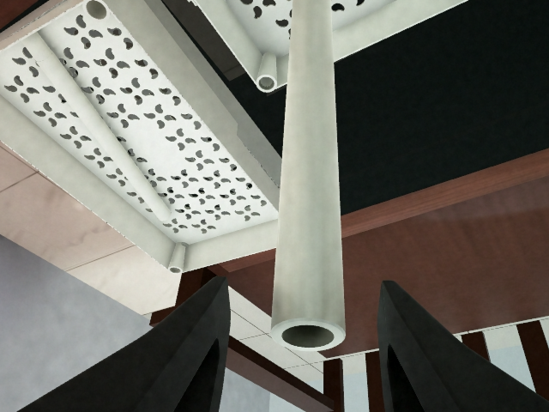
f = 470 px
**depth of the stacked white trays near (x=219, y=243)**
The depth is 60.2 cm.

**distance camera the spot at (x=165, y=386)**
Close to 6.9 cm.

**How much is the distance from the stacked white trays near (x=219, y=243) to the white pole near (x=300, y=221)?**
approx 49.7 cm

